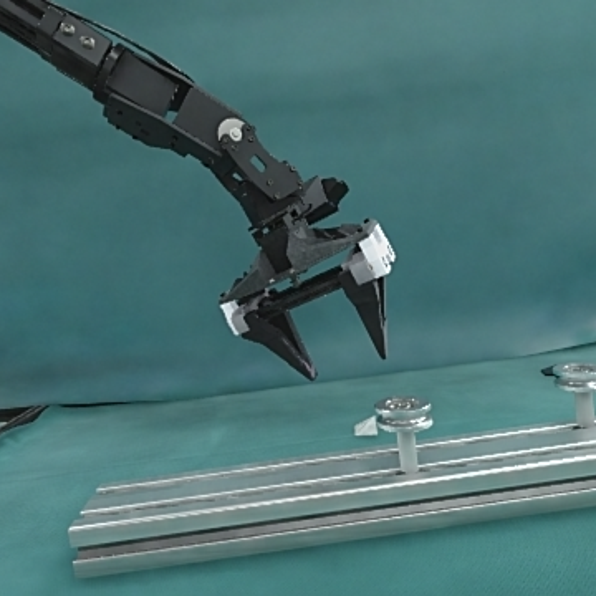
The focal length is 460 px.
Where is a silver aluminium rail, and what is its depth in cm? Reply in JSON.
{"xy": [398, 490], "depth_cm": 26.4}
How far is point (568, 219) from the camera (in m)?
0.673
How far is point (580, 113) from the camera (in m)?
0.669
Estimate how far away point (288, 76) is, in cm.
66.0
